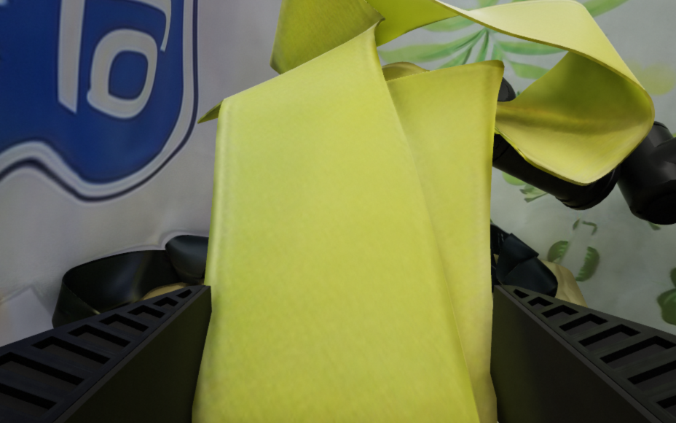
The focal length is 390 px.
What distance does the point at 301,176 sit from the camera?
9.8 cm

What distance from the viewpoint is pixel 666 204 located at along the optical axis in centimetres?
43.8

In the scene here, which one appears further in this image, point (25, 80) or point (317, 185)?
point (25, 80)

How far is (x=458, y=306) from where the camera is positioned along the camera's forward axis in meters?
0.09

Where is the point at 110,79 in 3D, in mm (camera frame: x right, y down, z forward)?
(-191, -110, 329)

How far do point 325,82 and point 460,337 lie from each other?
84 millimetres

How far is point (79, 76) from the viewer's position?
30.4 cm

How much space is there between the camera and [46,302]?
0.37m

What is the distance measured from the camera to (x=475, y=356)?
0.09m

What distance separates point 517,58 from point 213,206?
65.7cm

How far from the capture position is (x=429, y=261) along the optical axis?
76mm

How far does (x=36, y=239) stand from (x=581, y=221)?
0.73 m

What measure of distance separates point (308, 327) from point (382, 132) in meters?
0.05

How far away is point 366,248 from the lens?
0.08 metres

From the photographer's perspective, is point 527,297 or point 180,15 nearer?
point 527,297

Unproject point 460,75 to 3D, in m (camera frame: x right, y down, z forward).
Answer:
(0.039, -0.043, 0.122)

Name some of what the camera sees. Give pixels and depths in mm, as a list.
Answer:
- yellow resistance band (294, 257): 84 mm

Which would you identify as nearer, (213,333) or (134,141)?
(213,333)
